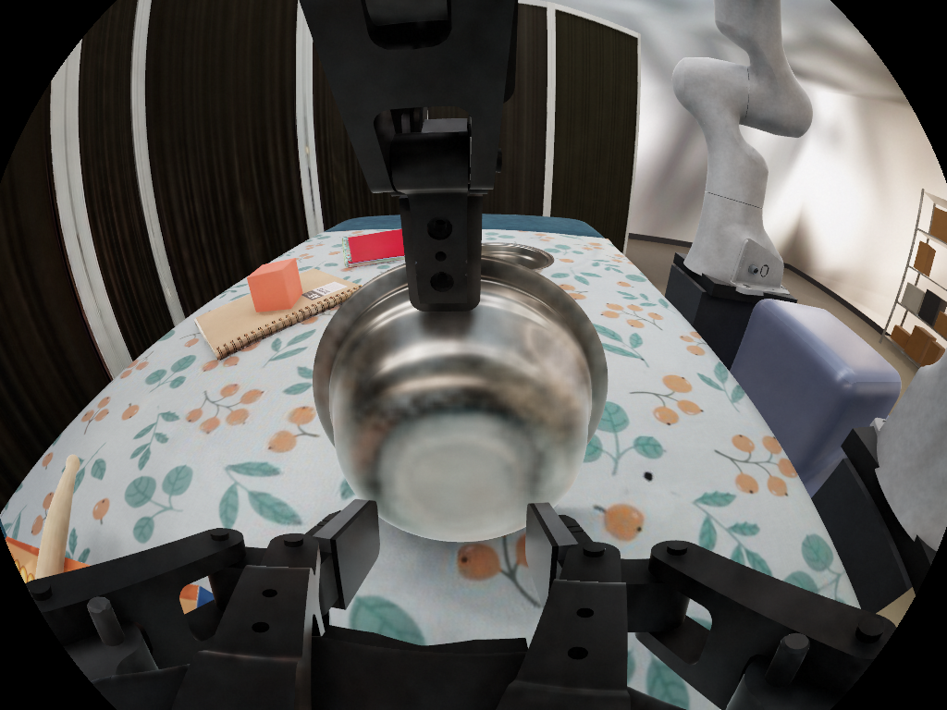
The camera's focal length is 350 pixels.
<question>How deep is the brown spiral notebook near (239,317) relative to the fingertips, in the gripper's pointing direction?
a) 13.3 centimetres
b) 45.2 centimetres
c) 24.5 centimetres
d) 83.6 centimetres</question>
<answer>c</answer>
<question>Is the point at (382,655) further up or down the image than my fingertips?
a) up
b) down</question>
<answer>b</answer>
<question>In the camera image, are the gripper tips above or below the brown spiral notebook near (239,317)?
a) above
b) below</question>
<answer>b</answer>
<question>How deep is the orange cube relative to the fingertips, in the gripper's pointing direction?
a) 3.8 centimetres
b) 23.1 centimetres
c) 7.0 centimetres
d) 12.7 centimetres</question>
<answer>b</answer>
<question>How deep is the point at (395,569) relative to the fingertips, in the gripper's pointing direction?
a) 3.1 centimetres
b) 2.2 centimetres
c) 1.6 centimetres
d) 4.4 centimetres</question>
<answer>d</answer>
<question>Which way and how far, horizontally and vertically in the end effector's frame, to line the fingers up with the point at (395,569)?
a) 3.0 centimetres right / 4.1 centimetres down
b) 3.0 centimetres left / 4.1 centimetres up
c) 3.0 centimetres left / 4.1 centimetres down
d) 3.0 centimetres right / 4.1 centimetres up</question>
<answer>c</answer>
